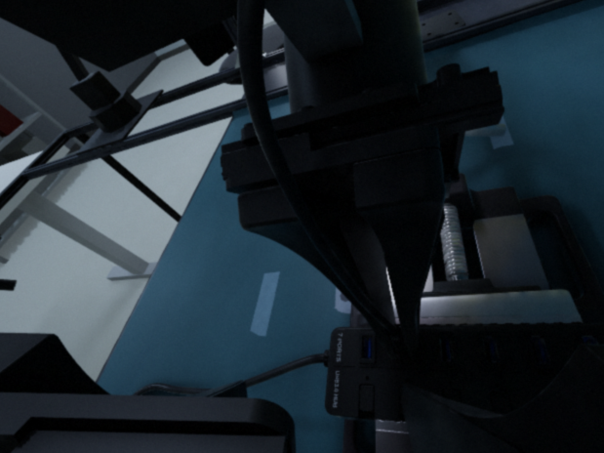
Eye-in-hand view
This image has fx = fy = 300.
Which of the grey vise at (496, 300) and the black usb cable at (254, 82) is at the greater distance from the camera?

the grey vise

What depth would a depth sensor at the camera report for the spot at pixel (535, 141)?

approx. 0.268 metres

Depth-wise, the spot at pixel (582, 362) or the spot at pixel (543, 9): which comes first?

the spot at pixel (582, 362)

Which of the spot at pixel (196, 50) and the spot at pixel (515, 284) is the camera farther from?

the spot at pixel (196, 50)

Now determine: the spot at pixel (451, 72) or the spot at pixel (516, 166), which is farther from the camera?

the spot at pixel (516, 166)

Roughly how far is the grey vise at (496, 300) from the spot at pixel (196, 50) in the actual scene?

approx. 1.972 metres

